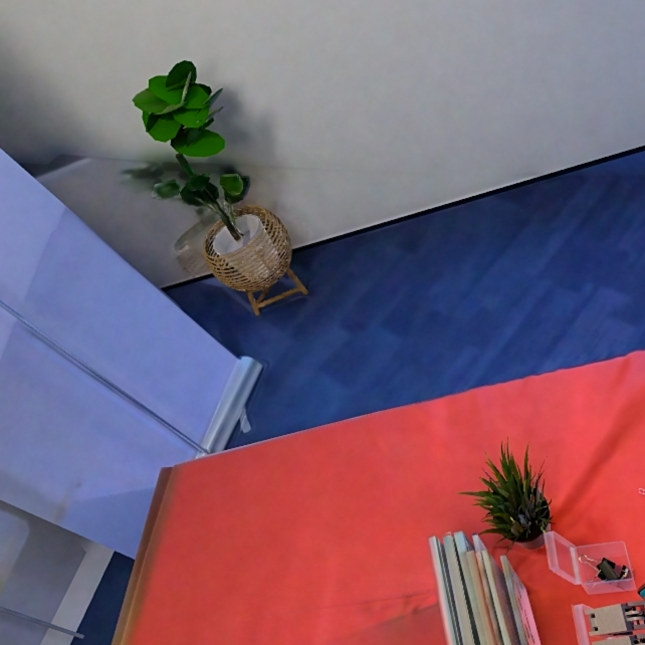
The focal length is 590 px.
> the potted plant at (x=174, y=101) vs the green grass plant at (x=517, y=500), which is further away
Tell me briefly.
The potted plant is more distant.
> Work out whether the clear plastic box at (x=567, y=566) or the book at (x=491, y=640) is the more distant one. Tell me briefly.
The clear plastic box.
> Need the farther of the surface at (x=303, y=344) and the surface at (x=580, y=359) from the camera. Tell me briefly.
My answer is the surface at (x=303, y=344).
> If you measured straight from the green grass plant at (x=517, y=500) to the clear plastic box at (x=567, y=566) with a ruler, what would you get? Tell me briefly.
0.11 m or so.
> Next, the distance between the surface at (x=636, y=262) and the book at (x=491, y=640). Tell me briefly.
roughly 1.75 m
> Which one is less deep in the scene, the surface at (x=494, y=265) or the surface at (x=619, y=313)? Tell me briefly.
The surface at (x=619, y=313), it seems.
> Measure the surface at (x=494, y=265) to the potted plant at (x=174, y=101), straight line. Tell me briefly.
Best guess: 1.38 m.
